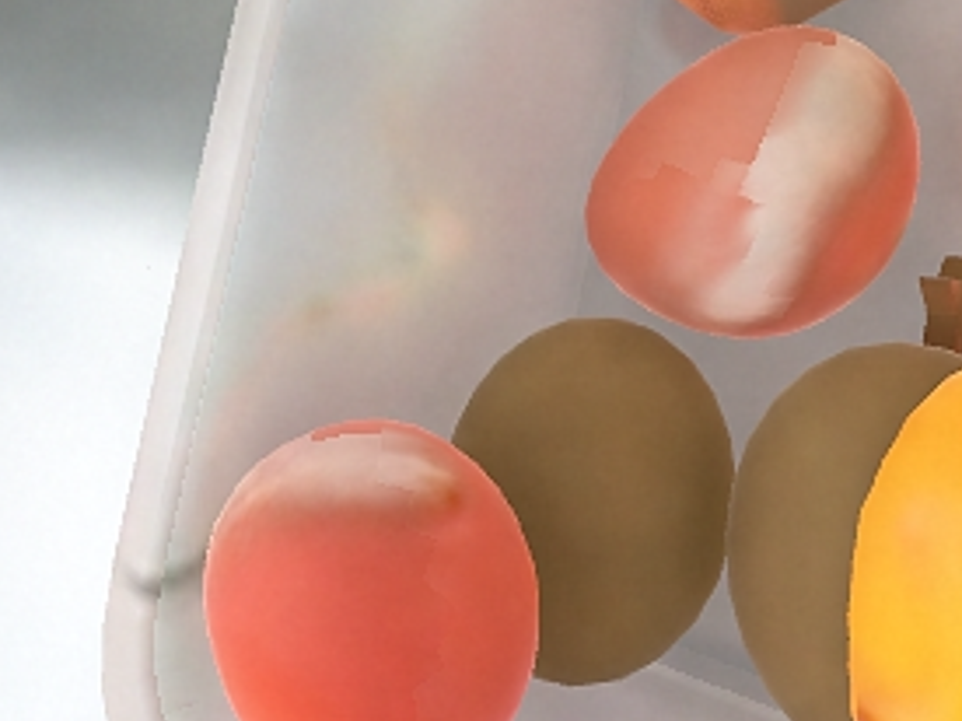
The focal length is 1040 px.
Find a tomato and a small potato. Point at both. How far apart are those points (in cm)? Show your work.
Tomato: pixel (337, 656), depth ≈ 11.5 cm
Small potato: pixel (792, 561), depth ≈ 12.7 cm
Offset in the image plane ≈ 5.5 cm
Depth offset = 12.7 − 11.5 = 1.2 cm
Straight-line distance = √(offset in the image plane² + depth offset²) = √(5.5² + 1.2²) = 5.6 cm
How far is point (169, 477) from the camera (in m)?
0.143
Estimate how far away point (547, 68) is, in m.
0.188
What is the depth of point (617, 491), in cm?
14.4
